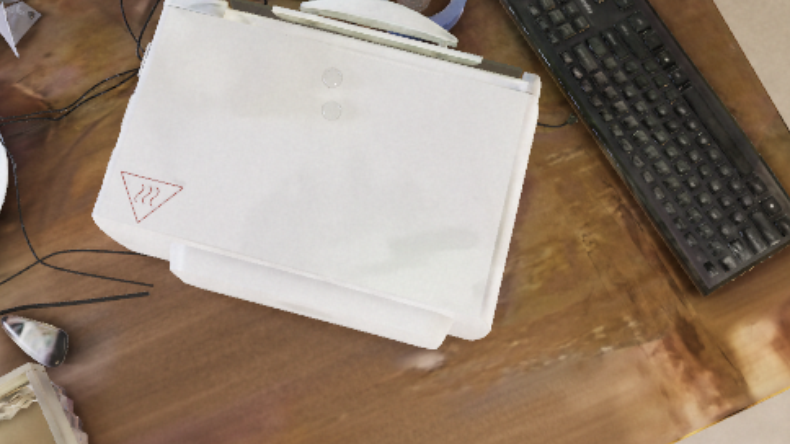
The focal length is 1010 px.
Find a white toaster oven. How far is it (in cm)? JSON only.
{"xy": [213, 175], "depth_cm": 87.0}
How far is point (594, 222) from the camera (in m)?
1.048
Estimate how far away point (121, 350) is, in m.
1.029
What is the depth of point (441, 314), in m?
0.862
